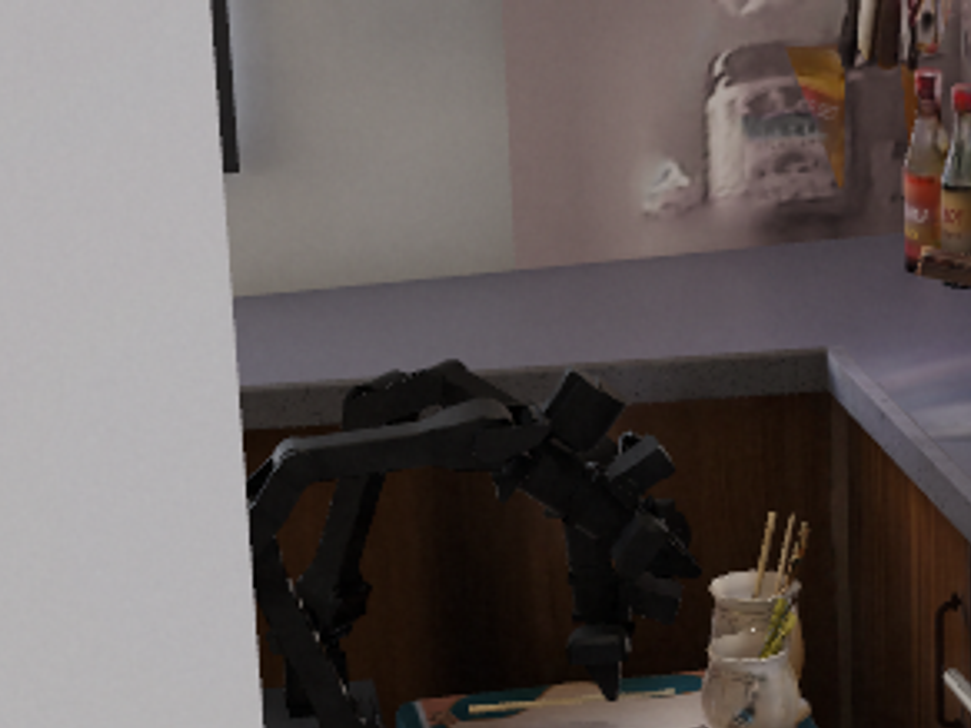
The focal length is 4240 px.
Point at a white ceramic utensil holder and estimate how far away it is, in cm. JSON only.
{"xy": [746, 696], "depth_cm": 436.3}
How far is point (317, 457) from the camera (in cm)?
403.1
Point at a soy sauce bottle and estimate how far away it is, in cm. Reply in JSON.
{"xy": [969, 217], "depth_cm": 493.9}
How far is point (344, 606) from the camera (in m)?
4.537
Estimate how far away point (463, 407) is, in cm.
407.1
